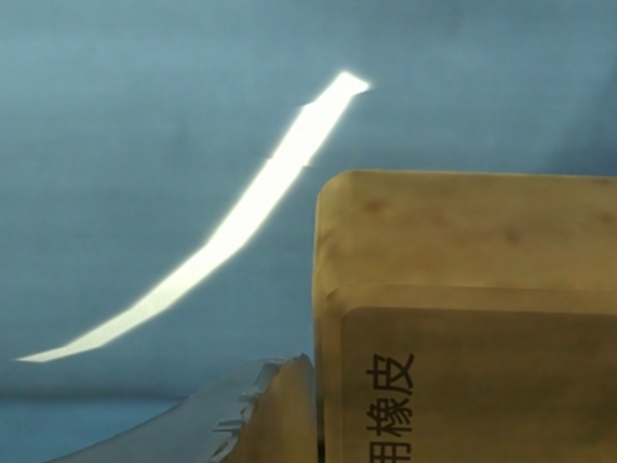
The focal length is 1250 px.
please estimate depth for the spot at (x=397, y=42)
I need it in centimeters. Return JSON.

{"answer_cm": 14.2}

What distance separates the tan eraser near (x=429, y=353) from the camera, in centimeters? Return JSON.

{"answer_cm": 7.5}

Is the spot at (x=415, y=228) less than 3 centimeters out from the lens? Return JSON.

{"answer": false}

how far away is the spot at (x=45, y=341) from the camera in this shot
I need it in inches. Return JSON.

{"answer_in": 6.1}

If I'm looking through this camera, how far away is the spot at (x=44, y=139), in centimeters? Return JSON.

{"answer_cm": 14.7}

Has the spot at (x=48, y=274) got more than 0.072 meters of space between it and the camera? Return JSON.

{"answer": true}

